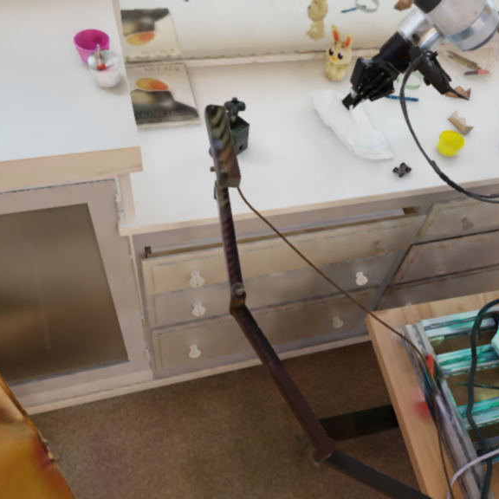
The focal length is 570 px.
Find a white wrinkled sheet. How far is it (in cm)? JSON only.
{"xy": [329, 105], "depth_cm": 124.0}
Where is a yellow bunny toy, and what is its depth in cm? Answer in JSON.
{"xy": [338, 55], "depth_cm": 133.2}
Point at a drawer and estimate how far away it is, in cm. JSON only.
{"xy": [420, 256], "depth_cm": 155.0}
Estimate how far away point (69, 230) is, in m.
1.081
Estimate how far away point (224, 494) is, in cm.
165.0
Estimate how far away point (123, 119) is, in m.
0.933
